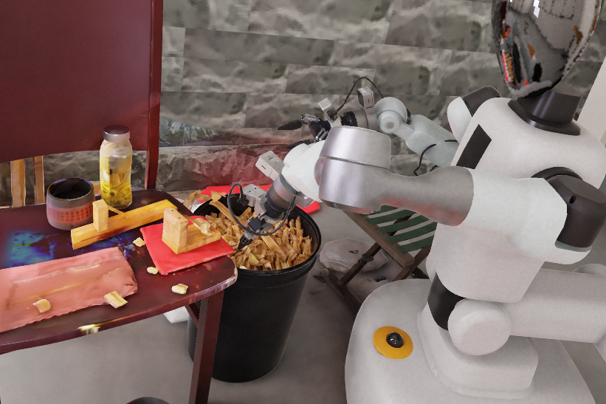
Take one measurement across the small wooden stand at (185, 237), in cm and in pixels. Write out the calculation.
Physical span: about 7.8 cm
Opposite edges: (178, 253), (194, 219)
Span in the image = sqrt((194 - 178)^2 + (253 - 219)^2) = 38 px
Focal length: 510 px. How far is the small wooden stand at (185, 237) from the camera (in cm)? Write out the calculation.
Depth = focal length * physical span / span in the image = 510 * 7.8 / 38 = 104.7 cm
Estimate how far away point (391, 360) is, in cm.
112.3
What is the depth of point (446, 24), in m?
2.23
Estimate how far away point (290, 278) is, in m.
1.17
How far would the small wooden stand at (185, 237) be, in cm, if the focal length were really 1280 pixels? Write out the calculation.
Depth = focal length * physical span / span in the image = 1280 * 7.8 / 38 = 262.7 cm
